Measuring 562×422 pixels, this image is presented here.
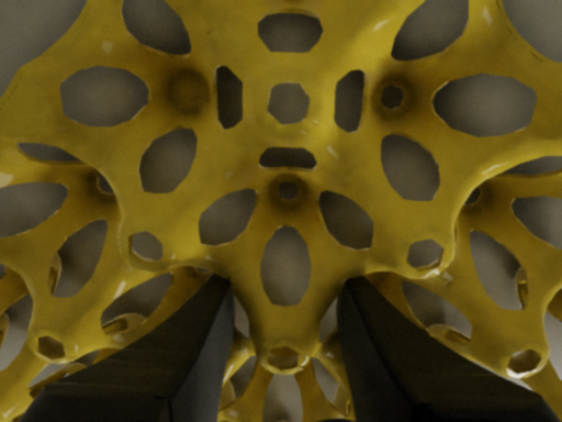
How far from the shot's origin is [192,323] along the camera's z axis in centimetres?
8.3

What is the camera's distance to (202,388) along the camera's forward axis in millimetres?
76

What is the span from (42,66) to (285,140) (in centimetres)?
6.2

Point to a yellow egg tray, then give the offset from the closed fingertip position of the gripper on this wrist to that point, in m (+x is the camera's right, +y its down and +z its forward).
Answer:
(67, 339), offset (-0.063, 0.009, -0.024)

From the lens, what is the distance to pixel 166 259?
0.281 ft

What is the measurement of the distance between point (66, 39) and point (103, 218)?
2.40 inches

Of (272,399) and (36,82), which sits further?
(272,399)

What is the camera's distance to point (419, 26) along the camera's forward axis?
10.7 cm

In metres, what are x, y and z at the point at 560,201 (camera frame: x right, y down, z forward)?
(0.104, -0.003, 0.129)

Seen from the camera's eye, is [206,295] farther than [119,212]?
No

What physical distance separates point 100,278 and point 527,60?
128mm

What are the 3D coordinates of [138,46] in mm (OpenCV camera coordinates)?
(-39, -44, 94)

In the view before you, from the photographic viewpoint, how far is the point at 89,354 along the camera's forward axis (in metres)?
0.17

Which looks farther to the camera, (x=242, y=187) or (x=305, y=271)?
(x=305, y=271)

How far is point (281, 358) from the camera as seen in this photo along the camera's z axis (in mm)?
109

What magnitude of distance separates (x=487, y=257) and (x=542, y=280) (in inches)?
1.30

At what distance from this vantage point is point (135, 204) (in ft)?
0.29

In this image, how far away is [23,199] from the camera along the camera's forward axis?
5.32 inches
